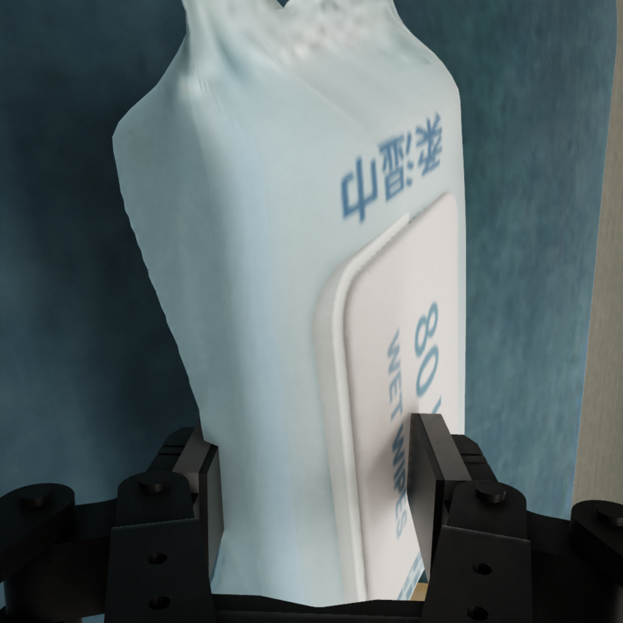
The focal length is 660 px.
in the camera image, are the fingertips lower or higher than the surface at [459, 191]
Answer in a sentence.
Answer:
The fingertips are lower in the camera image.
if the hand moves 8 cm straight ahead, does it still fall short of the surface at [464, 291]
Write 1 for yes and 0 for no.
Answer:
0
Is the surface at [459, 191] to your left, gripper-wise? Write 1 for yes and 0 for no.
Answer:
0
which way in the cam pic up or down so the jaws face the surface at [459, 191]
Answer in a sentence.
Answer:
The gripper, to aim squarely at the surface at [459, 191], must move in the image up.
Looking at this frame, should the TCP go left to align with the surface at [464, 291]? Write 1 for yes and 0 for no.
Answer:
0
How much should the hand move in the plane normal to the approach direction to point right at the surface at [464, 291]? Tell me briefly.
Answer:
It's 4.2 cm right and 3.0 cm up.
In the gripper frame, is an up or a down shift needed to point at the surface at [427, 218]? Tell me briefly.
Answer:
Shift up.
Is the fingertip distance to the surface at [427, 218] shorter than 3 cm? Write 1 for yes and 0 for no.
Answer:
0
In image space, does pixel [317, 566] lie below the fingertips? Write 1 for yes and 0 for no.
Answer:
1.
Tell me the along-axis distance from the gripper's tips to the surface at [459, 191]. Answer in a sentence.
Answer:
Looking down the gripper's axis, the fingertips are behind the surface at [459, 191] by 3.7 cm.
